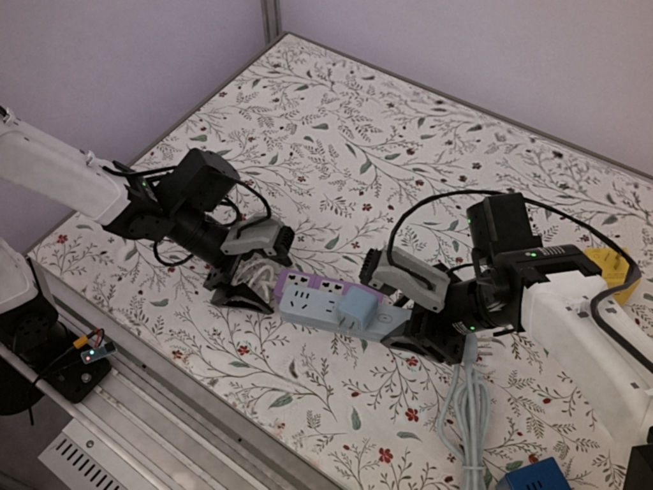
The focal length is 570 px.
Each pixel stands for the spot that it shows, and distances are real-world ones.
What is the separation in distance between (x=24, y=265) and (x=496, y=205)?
21.60 inches

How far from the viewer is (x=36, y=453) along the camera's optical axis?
146.7 centimetres

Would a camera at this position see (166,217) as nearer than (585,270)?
No

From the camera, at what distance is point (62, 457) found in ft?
2.359

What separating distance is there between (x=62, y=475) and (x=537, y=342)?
0.596m

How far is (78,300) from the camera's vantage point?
86.5 centimetres

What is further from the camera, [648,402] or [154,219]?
[154,219]

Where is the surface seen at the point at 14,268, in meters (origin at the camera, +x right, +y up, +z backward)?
(-0.355, -0.026, -0.643)

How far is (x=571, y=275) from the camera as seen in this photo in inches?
18.16

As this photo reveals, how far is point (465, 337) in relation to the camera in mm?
644

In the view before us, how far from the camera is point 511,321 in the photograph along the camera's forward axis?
1.644ft

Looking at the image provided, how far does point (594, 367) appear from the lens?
385 mm

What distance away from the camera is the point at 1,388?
2.532ft

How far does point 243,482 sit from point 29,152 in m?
0.448

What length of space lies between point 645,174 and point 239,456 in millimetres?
790

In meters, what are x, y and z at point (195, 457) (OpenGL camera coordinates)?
(-0.165, -0.267, -0.711)

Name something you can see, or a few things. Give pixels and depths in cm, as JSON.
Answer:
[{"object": "light blue plug", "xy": [360, 299], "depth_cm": 67.6}]

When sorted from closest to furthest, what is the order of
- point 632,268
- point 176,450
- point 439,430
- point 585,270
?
point 585,270 < point 632,268 < point 439,430 < point 176,450
